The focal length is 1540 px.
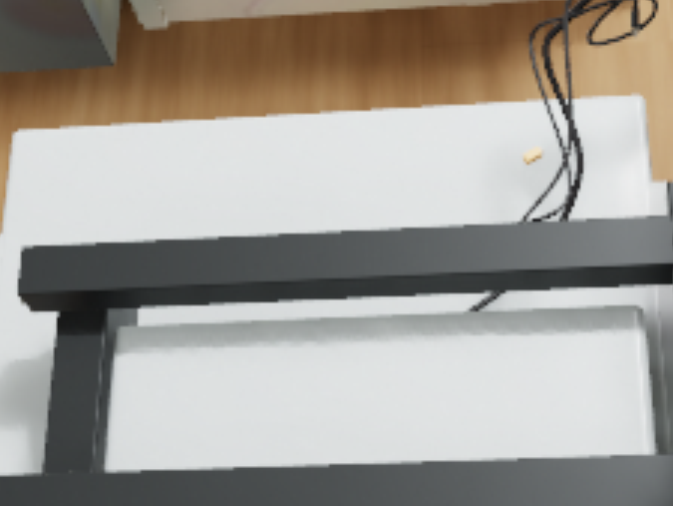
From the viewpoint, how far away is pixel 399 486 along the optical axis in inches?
41.91

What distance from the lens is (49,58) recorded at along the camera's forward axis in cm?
212.8

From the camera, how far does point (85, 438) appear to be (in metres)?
1.151

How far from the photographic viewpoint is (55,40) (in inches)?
82.09

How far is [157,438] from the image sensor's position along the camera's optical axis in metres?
1.163

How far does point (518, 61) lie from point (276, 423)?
3.381ft

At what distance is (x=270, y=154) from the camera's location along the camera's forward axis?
4.375ft

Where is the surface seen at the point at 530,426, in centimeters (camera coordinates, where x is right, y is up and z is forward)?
(14.2, -12.7, 112.8)

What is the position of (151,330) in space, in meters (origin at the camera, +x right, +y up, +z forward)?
(-0.144, -0.060, 1.200)

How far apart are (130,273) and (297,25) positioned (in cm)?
103.7

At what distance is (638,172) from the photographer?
4.200 ft

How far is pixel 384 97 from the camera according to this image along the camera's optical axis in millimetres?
2070

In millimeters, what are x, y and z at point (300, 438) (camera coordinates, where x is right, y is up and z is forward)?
(-27, -137, 1148)

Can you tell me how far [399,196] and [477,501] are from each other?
1.089 feet

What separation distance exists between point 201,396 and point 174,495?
0.354 ft

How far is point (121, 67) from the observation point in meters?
2.146

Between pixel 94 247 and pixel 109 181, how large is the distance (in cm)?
18.2
